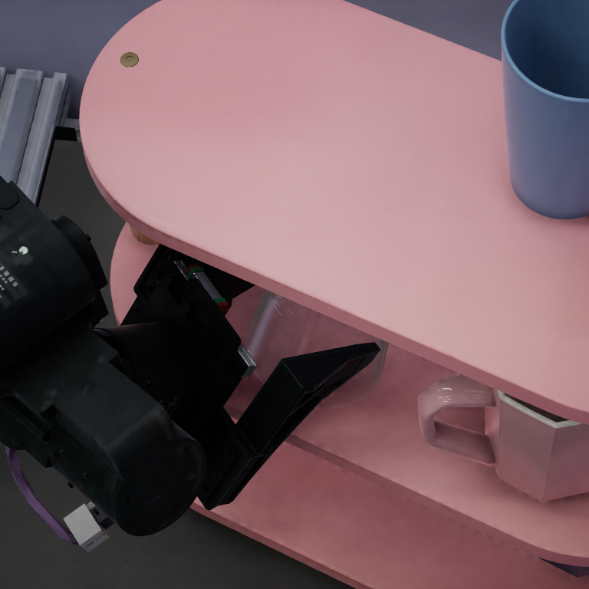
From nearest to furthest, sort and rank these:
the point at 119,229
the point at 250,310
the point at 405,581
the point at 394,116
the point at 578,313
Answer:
the point at 578,313, the point at 394,116, the point at 250,310, the point at 405,581, the point at 119,229

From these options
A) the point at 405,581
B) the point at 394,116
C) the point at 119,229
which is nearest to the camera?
the point at 394,116

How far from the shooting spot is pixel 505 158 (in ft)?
3.506

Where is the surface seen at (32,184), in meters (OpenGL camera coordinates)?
(-0.198, 0.083, -1.510)

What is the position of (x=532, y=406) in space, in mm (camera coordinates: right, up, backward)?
(139, -66, -1167)

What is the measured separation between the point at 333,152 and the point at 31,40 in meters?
0.527

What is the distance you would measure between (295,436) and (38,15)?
1.595 ft

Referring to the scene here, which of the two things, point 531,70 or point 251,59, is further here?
point 251,59

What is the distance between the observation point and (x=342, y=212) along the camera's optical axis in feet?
3.455

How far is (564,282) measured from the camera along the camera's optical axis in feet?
3.369

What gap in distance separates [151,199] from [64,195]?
0.455 m

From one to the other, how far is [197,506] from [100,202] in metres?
0.276

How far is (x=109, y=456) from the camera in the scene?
0.956 m

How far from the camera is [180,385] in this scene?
1.073 meters

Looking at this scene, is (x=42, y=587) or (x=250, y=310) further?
(x=42, y=587)

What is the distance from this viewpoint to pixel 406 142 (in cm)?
107.6

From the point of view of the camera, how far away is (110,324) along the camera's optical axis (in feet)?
4.738

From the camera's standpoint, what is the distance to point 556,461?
3.554 feet

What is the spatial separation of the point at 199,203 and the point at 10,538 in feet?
1.293

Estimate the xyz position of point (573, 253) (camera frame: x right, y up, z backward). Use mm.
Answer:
(144, 21, -1036)

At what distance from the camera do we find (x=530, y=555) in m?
1.312

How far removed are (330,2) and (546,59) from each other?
0.156m

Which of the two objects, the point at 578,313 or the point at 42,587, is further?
the point at 42,587
